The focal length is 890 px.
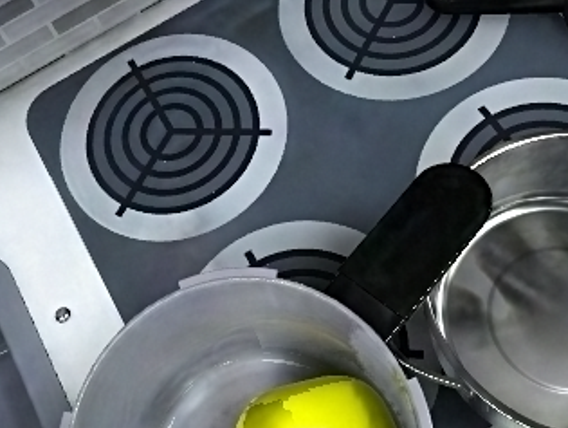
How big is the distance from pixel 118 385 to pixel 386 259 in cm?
11.1

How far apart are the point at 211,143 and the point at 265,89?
0.131 ft

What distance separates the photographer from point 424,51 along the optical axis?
1.465 ft

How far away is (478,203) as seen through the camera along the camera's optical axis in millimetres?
331

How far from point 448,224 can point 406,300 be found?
0.107ft

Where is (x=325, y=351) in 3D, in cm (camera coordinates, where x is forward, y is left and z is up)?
(38.4, -1.7, -5.7)

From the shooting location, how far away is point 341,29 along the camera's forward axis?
1.502ft

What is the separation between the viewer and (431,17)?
454mm

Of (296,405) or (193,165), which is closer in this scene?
(296,405)

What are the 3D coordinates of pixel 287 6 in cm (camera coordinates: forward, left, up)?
(46.8, -0.2, 11.1)

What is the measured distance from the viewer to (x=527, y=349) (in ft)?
1.261

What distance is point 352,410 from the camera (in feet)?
1.073

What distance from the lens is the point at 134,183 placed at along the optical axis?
438 millimetres

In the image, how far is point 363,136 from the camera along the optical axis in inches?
17.03

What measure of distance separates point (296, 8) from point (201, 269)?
15.1cm

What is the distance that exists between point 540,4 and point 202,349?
233 millimetres

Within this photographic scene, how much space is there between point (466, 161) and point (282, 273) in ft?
0.330

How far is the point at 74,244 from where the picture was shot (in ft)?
1.410

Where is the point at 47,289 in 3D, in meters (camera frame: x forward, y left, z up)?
(0.422, 0.113, -0.036)
